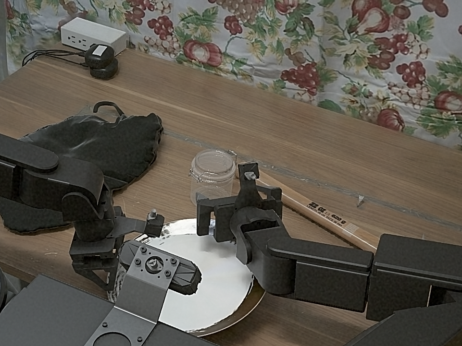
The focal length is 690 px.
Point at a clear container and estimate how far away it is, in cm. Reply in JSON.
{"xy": [216, 176], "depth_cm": 121.6}
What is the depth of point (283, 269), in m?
0.973
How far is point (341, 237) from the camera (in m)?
1.248
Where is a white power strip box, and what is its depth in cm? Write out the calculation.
Position in the image: (83, 37)
Endpoints: (60, 28), (125, 48)
Apparent size = √((125 − 60)² + (48 − 28)²) = 68 px
True size ≈ 15.9 cm
Distance = focal length × true size ÷ apparent size = 690 × 15.9 ÷ 68 = 161.3 cm
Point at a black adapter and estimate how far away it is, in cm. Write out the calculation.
Position in the image: (95, 56)
Endpoints: (84, 56), (114, 56)
Apparent size = 114 − 84 = 30 px
True size ≈ 6.8 cm
Distance = focal length × true size ÷ apparent size = 690 × 6.8 ÷ 30 = 156.4 cm
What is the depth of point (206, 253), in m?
1.157
